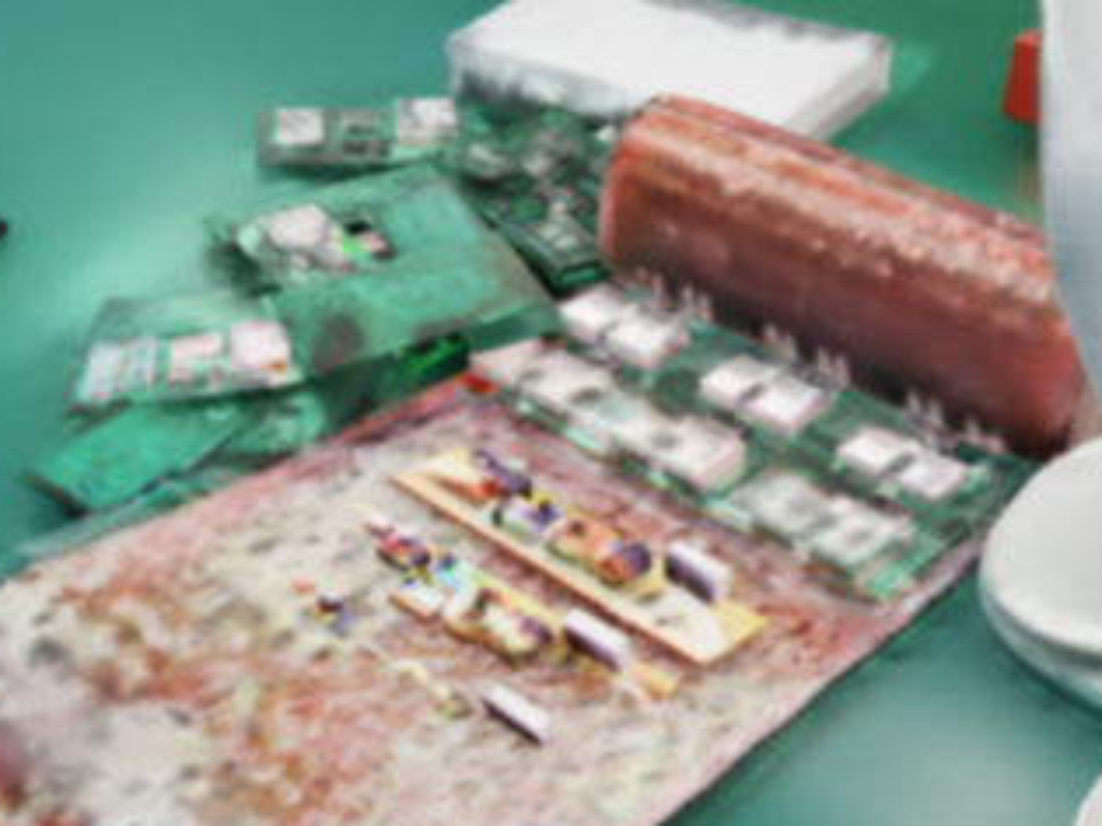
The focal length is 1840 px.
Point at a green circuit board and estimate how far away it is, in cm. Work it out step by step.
Position in the image: (390, 302)
Endpoints: (287, 337), (528, 268)
Size in the image = √((528 - 287)² + (337 - 268)²) = 251 px
Real size ≈ 6.8 cm
Depth = focal length × real size / size in the image = 1840 × 6.8 / 251 = 49.8 cm
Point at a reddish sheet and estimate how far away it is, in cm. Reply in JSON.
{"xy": [57, 792], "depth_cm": 37.3}
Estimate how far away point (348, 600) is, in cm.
42.3
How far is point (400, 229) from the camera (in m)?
0.517
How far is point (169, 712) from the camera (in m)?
0.387
